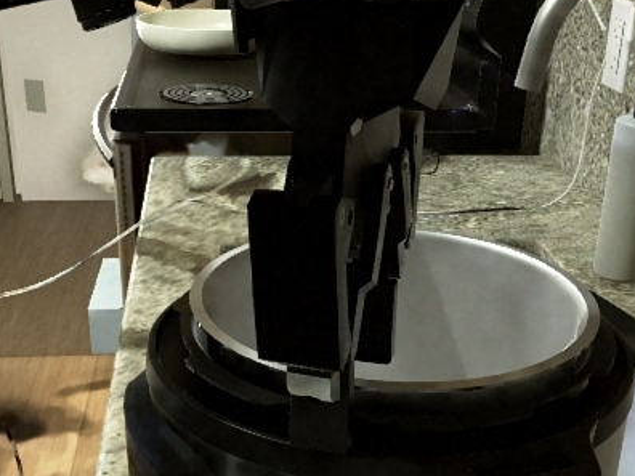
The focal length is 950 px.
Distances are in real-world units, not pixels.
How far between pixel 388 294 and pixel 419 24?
0.412 ft

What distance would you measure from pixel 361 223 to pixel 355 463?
0.317 feet

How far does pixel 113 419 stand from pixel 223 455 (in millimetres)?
387

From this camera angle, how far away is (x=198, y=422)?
0.390 m

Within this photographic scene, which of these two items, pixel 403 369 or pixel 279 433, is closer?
pixel 279 433

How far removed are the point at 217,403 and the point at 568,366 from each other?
0.156 metres

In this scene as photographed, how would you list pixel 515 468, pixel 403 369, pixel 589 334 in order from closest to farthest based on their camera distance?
pixel 515 468 < pixel 589 334 < pixel 403 369

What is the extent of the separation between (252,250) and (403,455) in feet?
0.396

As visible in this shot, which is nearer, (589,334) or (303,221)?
(303,221)

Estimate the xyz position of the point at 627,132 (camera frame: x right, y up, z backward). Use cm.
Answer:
(32.1, 10.9, -98.9)

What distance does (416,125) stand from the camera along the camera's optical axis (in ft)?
1.257

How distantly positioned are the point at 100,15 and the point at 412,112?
0.136 m

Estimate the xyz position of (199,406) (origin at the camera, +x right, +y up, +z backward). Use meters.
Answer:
(-0.049, -0.070, -0.391)

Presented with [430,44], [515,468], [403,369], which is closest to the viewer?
[430,44]

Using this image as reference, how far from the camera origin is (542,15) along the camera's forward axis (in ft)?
2.671

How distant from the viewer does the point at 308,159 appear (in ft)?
0.993

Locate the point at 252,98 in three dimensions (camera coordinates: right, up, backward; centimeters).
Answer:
(-11.0, 23.6, -165.0)

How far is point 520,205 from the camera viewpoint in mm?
1295

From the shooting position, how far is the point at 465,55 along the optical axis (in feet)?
5.230

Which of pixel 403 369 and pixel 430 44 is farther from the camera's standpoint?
pixel 403 369

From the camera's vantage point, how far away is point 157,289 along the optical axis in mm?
996

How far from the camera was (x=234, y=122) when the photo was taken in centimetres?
148.9

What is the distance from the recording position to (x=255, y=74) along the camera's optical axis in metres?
1.804
